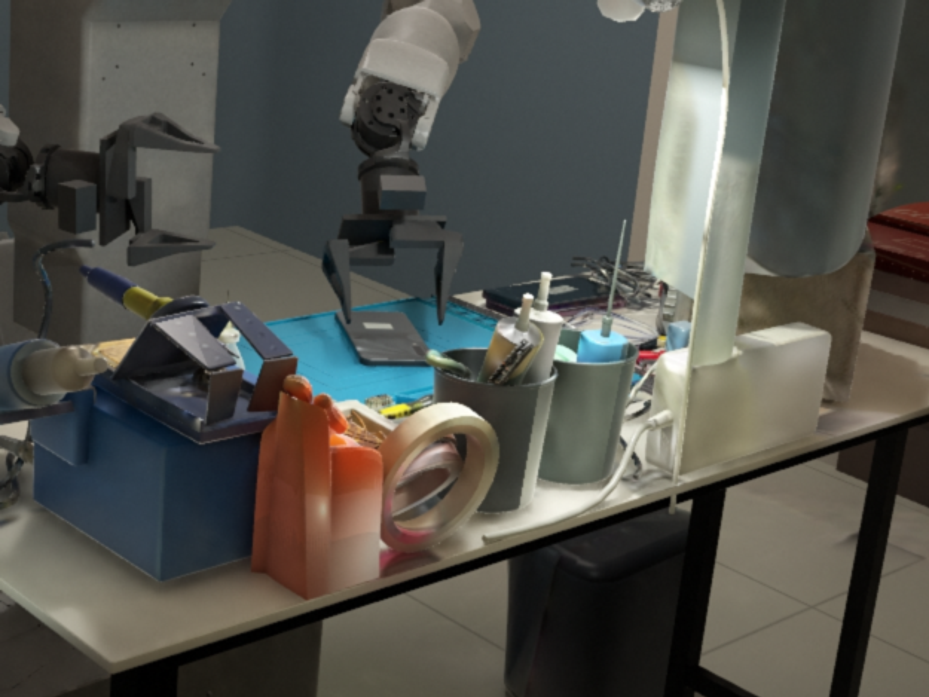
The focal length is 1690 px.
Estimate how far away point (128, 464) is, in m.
1.141
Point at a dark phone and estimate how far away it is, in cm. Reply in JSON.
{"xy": [388, 332], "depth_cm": 170.1}
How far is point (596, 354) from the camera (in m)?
1.368
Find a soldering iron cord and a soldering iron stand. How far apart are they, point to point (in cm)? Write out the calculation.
Soldering iron cord: at (69, 242), depth ≈ 124.0 cm
Soldering iron stand: at (164, 341), depth ≈ 115.7 cm
Gap across the image ≈ 11.6 cm
Depth gap = 124.0 − 115.7 = 8.3 cm
Straight-line distance = √(gap across the image² + depth gap²) = √(11.6² + 8.3²) = 14.3 cm
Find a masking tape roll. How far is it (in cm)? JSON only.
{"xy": [460, 421], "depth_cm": 120.7}
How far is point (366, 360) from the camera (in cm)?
161.6
